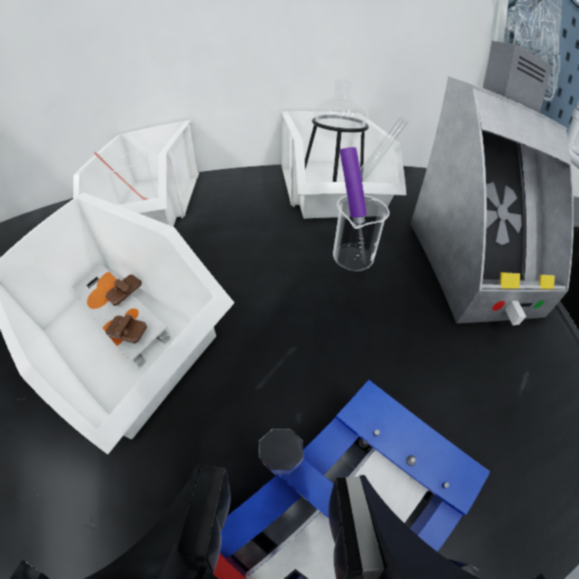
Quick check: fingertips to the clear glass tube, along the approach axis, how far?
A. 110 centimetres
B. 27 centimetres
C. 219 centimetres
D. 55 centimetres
B
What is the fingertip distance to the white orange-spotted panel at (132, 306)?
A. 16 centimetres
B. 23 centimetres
B
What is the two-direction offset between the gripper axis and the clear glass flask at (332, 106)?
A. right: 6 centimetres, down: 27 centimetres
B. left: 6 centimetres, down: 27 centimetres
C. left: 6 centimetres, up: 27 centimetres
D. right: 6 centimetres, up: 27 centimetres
D
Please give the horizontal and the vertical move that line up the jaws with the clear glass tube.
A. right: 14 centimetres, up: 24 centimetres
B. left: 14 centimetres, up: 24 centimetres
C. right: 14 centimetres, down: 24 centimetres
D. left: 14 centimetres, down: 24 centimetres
A
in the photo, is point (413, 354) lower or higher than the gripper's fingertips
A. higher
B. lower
A
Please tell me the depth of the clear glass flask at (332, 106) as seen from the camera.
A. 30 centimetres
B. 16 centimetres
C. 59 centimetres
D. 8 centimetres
A
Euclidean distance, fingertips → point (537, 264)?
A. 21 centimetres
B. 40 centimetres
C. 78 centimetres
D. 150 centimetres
B
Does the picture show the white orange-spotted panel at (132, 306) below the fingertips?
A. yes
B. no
B
